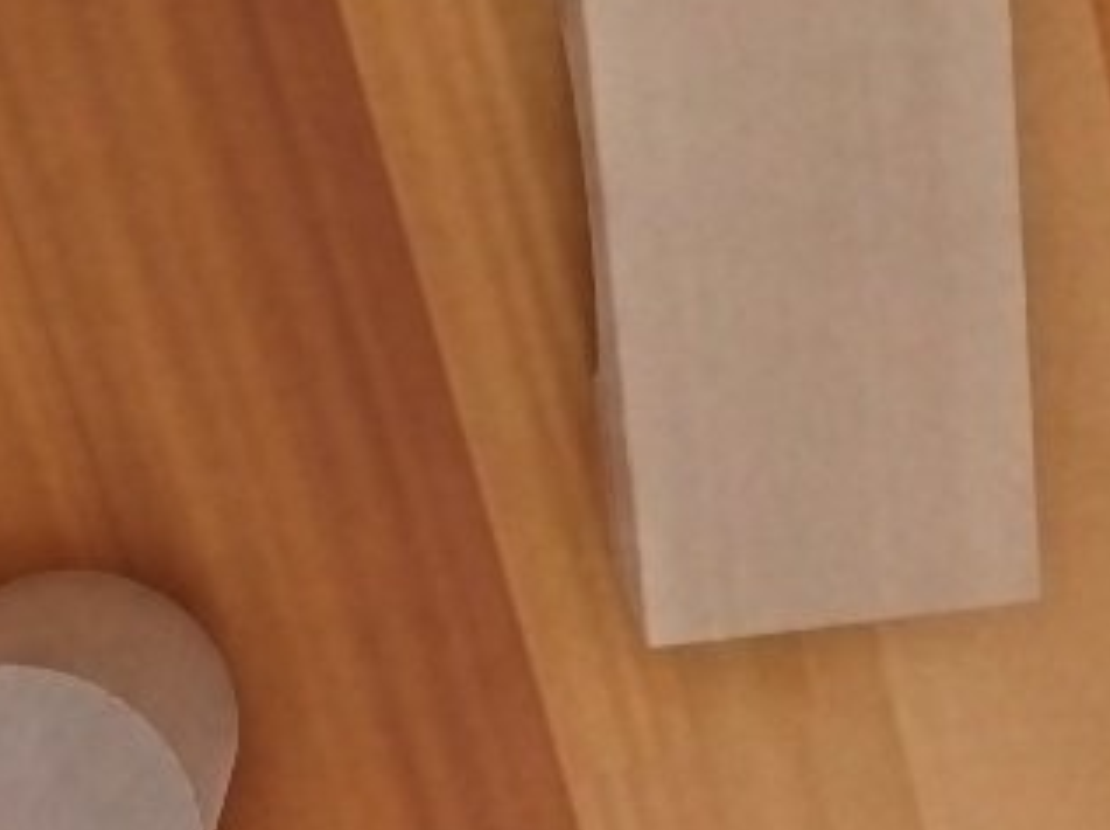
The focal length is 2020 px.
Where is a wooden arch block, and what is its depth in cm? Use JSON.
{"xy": [835, 19], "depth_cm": 13.7}
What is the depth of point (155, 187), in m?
0.168
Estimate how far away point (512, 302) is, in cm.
17.1
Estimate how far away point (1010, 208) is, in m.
0.140
